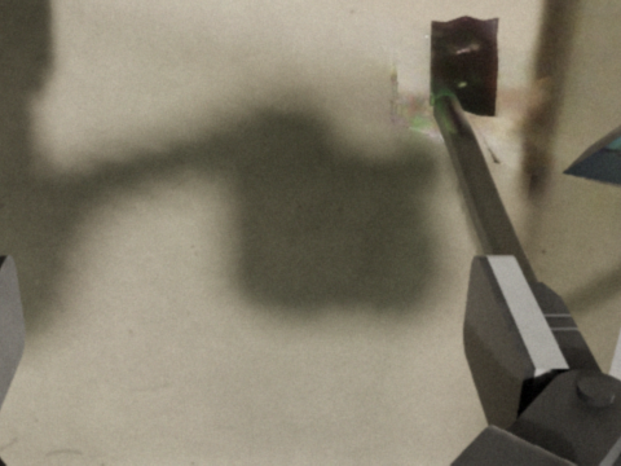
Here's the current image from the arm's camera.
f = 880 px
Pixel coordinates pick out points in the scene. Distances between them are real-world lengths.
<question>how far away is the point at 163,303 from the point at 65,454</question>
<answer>0.38 metres</answer>
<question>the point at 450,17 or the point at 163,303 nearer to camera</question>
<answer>The point at 450,17</answer>
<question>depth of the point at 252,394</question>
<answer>1.52 metres</answer>
